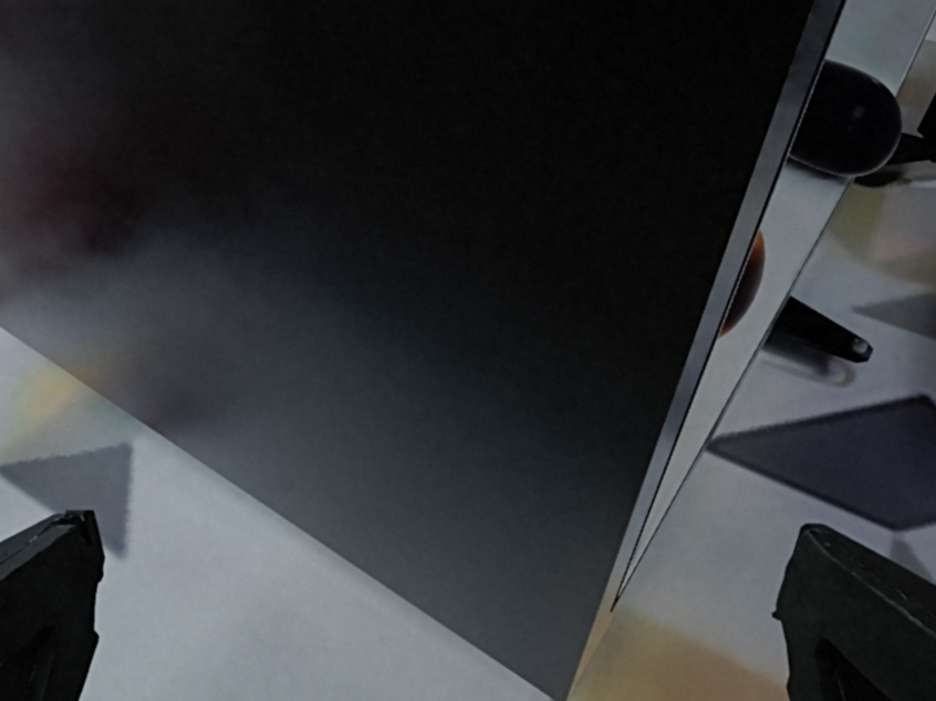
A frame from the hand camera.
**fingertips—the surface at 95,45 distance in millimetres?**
140 millimetres

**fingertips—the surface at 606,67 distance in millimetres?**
69 millimetres

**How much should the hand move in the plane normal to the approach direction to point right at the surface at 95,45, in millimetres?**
left by 79 millimetres, up by 46 millimetres

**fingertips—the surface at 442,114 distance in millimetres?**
69 millimetres

